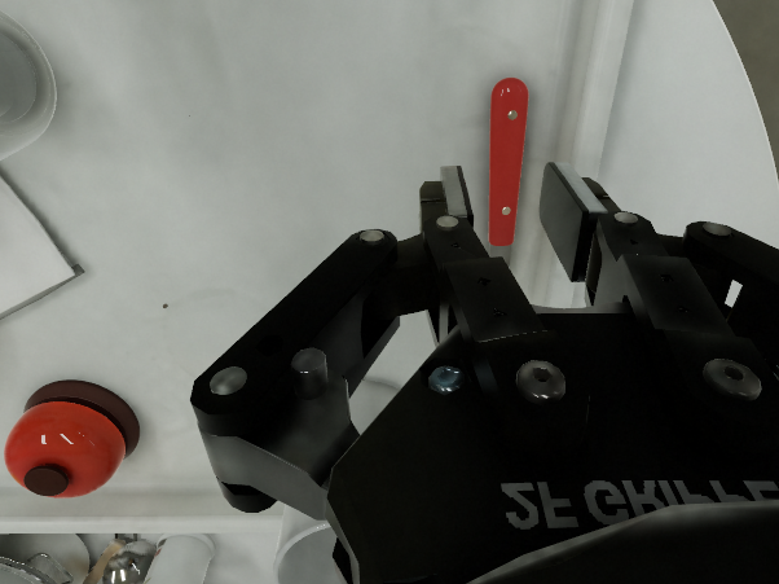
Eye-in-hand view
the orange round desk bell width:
2.5 in
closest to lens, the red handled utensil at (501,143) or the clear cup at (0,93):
the clear cup
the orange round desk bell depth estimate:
11.4 in
